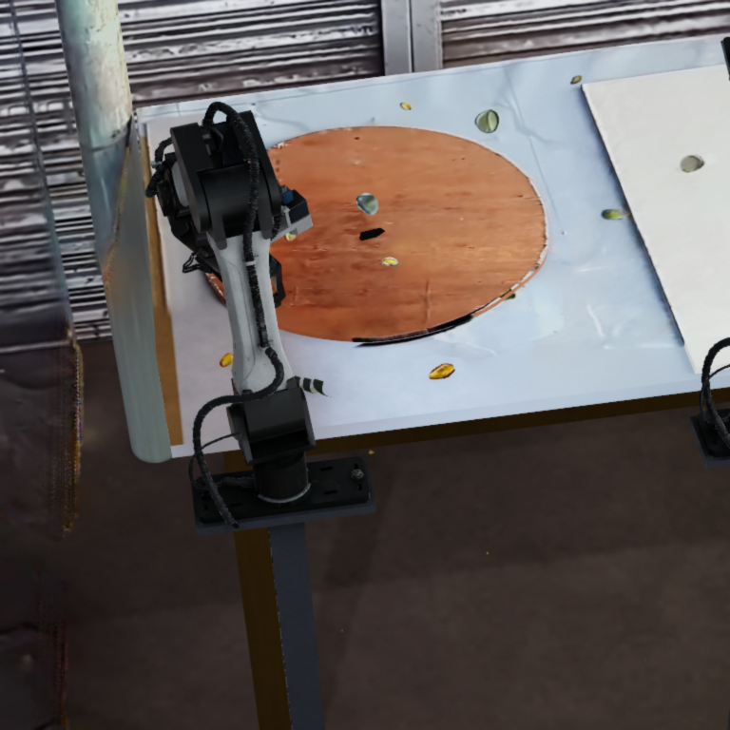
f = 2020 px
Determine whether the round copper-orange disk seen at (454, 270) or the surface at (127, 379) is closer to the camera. the round copper-orange disk seen at (454, 270)
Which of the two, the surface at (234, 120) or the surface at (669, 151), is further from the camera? the surface at (669, 151)
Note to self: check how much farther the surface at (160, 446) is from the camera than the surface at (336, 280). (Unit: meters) 0.78 metres
